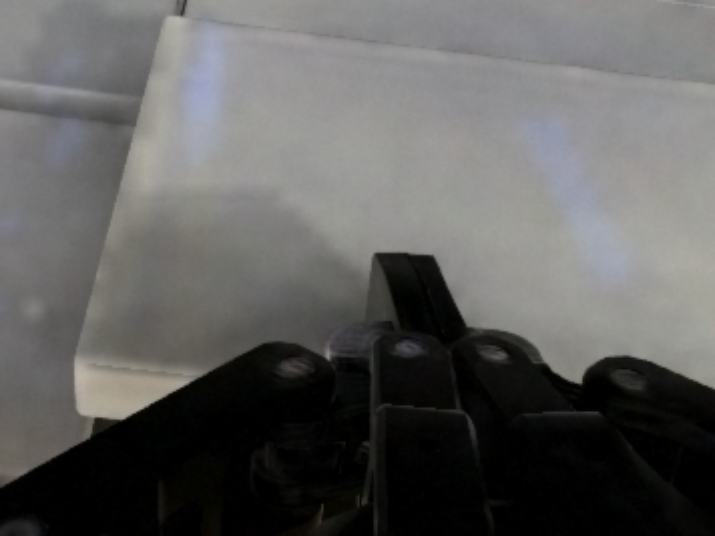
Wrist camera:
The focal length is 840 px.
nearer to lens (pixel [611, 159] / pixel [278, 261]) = Pixel [278, 261].
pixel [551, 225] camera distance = 218 millimetres.
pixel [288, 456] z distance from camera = 123 millimetres.
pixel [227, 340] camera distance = 170 millimetres.
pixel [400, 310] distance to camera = 145 millimetres.
